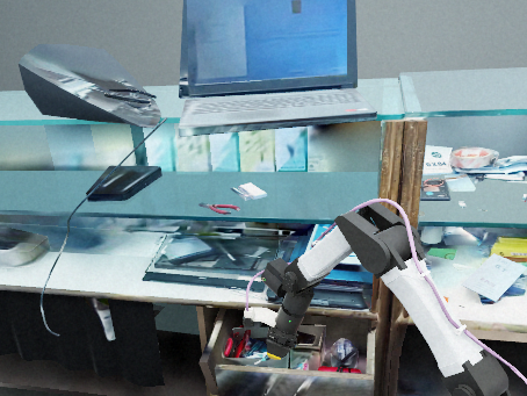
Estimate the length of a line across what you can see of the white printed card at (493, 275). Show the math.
True span ≈ 9.0 cm
Edges: (482, 264), (507, 289)
Span in pixels = √((507 - 482)² + (289 - 264)²) = 35 px
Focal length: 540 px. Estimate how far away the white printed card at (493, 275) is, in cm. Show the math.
Depth = focal length × true span / span in pixels = 540 × 9.0 / 35 = 138.9 cm
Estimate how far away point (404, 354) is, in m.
1.602
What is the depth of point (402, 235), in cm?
90.4
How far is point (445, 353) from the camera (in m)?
0.865
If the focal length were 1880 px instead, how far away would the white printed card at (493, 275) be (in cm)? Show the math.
Depth = focal length × true span / span in pixels = 1880 × 9.0 / 35 = 483.4 cm
